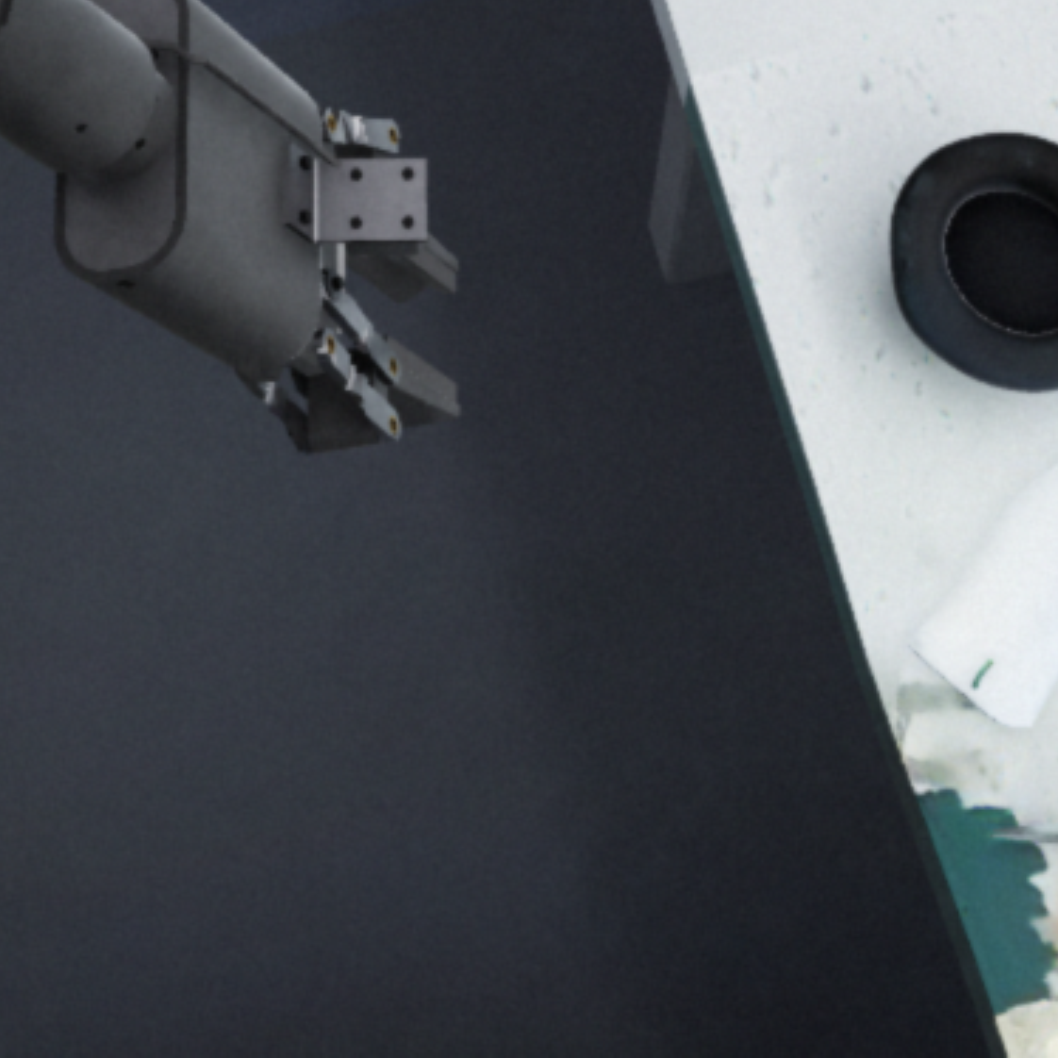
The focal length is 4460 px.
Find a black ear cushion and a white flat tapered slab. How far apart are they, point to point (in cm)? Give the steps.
Black ear cushion: pixel (1039, 315), depth ≈ 162.1 cm
White flat tapered slab: pixel (1000, 620), depth ≈ 161.2 cm
Difference across the image ≈ 11.2 cm
Depth difference = 162.1 - 161.2 = 0.9 cm
Distance = √(difference across the image² + depth difference²) = √(11.2² + 0.9²) = 11.2 cm
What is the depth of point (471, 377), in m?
2.431
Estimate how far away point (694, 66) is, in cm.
168.5
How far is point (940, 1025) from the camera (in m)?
2.322
